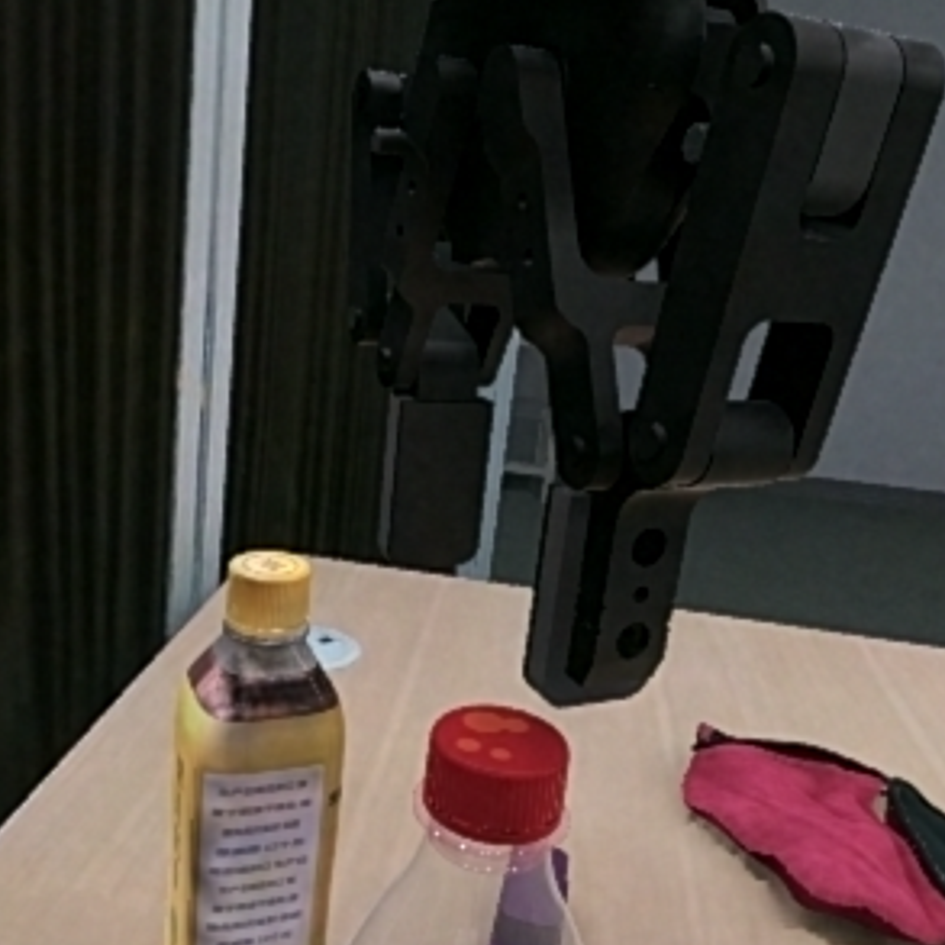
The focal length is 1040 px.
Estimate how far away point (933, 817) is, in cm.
60.2
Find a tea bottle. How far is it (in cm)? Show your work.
Position in the image: (253, 930)
Opposite edges: (171, 849), (335, 856)
Apparent size = sqrt((335 - 171)^2 + (856 - 849)^2) = 164 px
True size: about 6.1 cm
Distance = focal length * true size / apparent size = 1040 * 6.1 / 164 = 38.7 cm
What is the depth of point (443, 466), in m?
0.225
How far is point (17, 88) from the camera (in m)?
0.770
